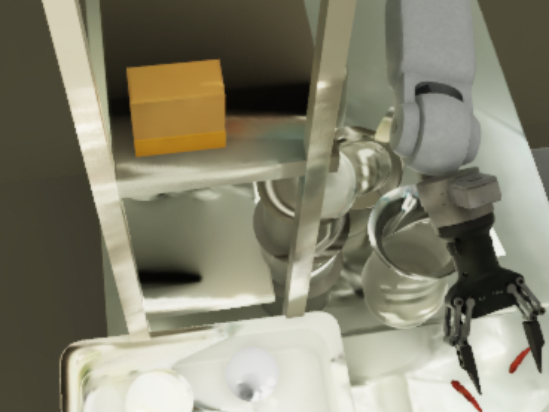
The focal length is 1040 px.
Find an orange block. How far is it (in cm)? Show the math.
Location: (179, 88)
Edges: (129, 104), (224, 95)
Size in pixels = sqrt((224 - 129)^2 + (104 - 95)^2) = 95 px
Real size: about 8.9 cm
Depth = focal length * real size / size in pixels = 1040 * 8.9 / 95 = 97.4 cm
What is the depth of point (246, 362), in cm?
135.3
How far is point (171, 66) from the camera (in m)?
1.002
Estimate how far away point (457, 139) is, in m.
1.155
